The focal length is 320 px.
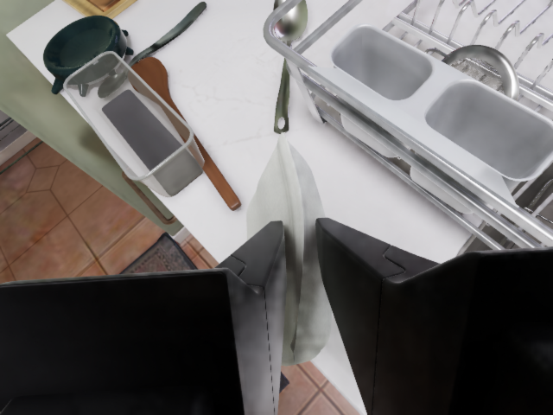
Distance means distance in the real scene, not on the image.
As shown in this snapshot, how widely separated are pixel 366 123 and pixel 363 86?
4.8 centimetres

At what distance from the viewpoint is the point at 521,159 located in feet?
0.734

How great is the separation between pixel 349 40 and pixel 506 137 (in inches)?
5.17

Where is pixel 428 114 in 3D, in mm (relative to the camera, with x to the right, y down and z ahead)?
(100, -61, 212)

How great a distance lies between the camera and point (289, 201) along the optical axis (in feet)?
0.338

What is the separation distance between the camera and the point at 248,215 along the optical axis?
0.519 ft

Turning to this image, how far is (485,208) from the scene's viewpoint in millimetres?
222

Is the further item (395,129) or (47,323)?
(395,129)

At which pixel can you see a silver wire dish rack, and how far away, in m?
[425,169], 0.240 m

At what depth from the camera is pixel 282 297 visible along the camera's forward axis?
8.3 cm

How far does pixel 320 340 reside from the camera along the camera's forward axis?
0.103m

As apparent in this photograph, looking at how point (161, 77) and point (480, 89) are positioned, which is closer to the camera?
point (480, 89)

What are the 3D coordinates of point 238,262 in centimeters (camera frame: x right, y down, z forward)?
(-0.8, 1.2, 6.8)

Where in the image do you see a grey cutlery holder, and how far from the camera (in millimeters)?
[479, 124], 231 millimeters

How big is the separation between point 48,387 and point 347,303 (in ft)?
0.190

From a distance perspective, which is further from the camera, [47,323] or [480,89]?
[480,89]

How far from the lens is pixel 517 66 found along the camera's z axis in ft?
1.004

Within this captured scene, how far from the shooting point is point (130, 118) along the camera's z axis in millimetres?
443

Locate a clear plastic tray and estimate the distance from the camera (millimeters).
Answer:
[103, 85], 452 millimeters

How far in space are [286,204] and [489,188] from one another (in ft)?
0.465

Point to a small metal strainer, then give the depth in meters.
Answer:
(504, 66), 0.287 meters
